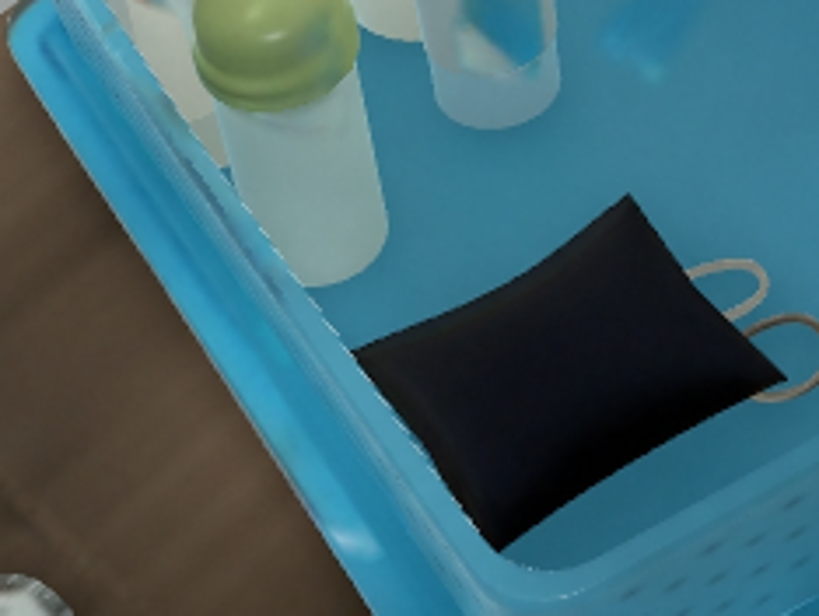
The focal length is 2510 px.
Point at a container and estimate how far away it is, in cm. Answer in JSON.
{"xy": [274, 15], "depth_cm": 56.2}
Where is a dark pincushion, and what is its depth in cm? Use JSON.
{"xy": [544, 425], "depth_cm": 55.6}
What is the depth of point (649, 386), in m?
0.56
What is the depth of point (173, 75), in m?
0.62
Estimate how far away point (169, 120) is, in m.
0.57
